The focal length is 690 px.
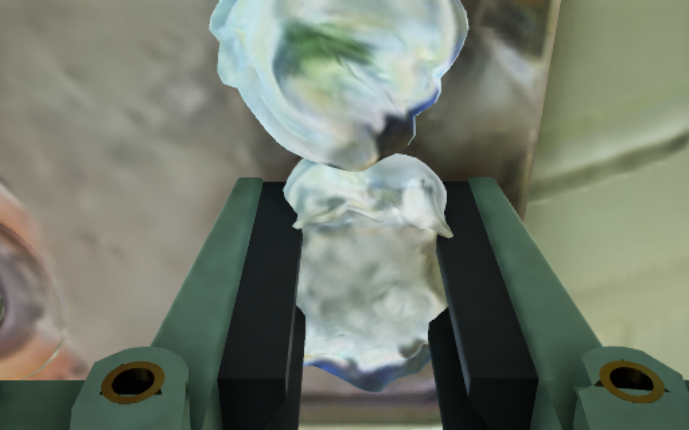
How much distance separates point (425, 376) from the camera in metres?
0.149

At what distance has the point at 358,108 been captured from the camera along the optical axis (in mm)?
96

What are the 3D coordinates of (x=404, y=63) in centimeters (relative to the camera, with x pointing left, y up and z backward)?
(-0.8, 1.9, -8.9)

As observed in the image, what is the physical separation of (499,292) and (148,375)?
46mm

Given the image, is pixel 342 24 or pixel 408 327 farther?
pixel 408 327

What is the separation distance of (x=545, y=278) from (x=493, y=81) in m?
0.038

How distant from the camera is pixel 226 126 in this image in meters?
0.118

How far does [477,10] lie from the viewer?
0.108m

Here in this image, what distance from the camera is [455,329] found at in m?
0.086

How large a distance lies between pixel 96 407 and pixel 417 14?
0.059m

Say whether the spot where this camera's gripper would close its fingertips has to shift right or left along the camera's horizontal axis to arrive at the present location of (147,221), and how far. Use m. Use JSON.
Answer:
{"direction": "left", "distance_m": 0.040}

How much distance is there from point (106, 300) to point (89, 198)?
0.024 m

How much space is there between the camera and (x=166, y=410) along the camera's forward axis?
64mm

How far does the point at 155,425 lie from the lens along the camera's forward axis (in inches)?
2.46

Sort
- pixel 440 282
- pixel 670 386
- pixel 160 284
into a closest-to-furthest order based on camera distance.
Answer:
1. pixel 670 386
2. pixel 440 282
3. pixel 160 284

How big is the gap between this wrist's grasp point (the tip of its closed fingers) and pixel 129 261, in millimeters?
47

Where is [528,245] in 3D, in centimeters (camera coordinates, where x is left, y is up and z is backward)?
(-2.6, -0.4, -9.9)

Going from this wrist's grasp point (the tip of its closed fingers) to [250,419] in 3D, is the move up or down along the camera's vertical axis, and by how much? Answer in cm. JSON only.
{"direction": "down", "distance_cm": 1.9}

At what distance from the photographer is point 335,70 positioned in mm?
87

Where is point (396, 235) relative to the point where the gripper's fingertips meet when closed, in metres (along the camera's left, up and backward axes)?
(-0.004, 0.001, 0.018)

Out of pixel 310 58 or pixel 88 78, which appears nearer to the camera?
pixel 310 58

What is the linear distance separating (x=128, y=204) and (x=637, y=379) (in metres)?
0.092

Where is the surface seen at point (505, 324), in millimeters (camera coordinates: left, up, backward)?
(-20, -13, -84)

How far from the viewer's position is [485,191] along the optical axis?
0.114 m

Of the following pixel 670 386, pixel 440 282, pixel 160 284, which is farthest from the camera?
pixel 160 284

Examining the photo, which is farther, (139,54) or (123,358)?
(139,54)

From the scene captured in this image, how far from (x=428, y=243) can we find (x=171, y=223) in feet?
0.169
